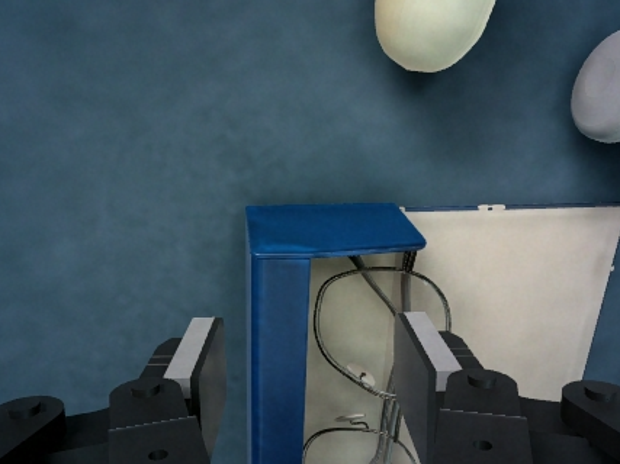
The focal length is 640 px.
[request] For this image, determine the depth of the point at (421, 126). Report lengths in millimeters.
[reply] 213
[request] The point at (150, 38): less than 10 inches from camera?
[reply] yes
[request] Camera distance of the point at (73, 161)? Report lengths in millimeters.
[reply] 203
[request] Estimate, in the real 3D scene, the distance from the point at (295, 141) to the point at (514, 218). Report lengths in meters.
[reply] 0.085
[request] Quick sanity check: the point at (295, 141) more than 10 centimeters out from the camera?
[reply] yes
